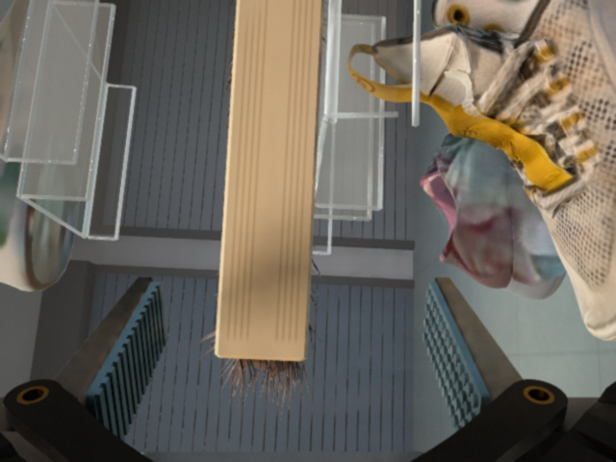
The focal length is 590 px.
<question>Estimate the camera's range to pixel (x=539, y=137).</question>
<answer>27.0 cm</answer>
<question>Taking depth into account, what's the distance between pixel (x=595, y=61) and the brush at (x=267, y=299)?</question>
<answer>16.5 cm</answer>
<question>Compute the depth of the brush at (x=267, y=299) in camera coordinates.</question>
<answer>20.9 cm</answer>
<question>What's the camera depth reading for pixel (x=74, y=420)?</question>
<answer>11.2 cm</answer>
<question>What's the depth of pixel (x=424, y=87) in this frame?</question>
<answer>26.4 cm</answer>
